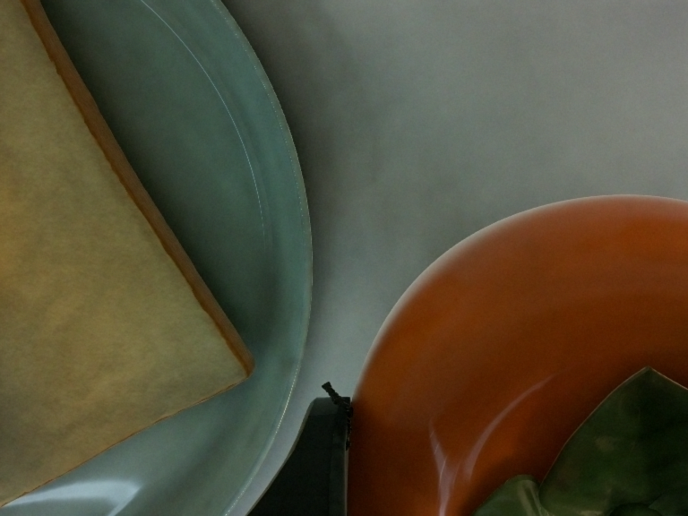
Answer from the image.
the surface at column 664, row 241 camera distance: 9.2 cm
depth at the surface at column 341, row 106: 17.7 cm
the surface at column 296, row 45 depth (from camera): 17.6 cm
